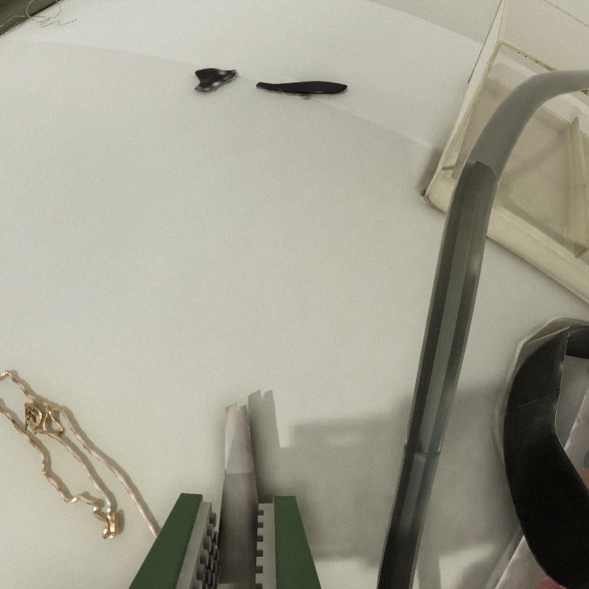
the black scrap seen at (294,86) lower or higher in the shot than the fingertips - Higher.
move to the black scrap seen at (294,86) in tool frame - Right: 2 cm, up: 15 cm, forward: 9 cm.
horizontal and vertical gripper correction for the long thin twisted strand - Left: 5 cm, up: 1 cm.
